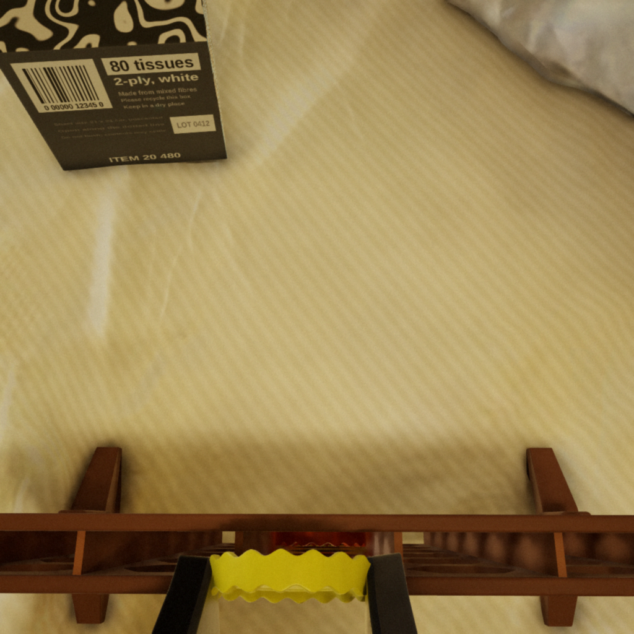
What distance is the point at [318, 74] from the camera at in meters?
0.453
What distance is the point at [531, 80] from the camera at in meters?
0.454
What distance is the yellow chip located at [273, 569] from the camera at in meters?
0.102
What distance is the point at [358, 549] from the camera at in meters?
0.254
